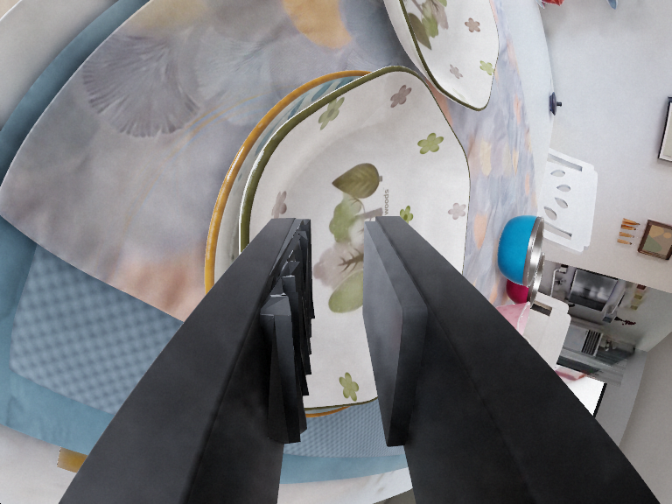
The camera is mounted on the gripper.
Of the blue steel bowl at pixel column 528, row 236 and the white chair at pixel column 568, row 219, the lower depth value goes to the blue steel bowl.
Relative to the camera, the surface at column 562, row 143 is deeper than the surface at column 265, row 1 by 904 mm.
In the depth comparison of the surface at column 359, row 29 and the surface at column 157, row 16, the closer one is the surface at column 157, row 16.
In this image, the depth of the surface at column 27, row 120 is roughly 70 mm.
